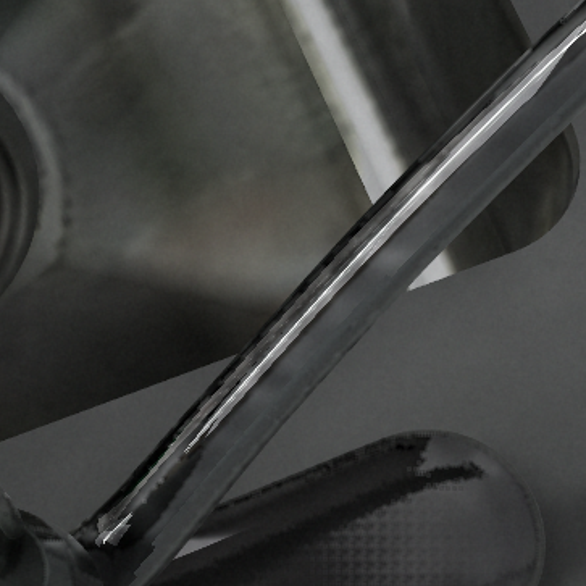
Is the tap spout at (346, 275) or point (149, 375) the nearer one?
The tap spout at (346, 275).

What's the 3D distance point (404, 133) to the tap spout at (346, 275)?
26.7 cm.

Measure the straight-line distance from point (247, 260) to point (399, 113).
7.0 cm.

